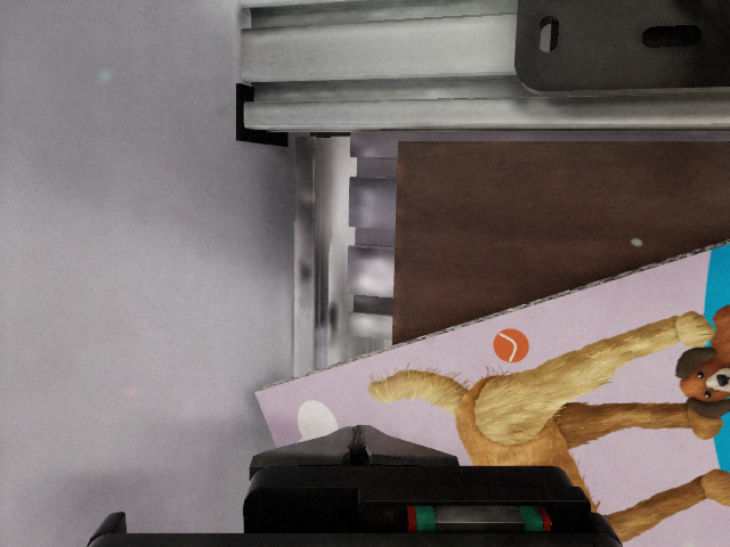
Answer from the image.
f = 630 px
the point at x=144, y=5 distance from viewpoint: 0.208 metres.
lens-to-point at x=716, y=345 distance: 0.214 metres.
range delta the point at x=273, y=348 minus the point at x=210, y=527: 0.045 metres.
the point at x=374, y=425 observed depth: 0.259 metres.
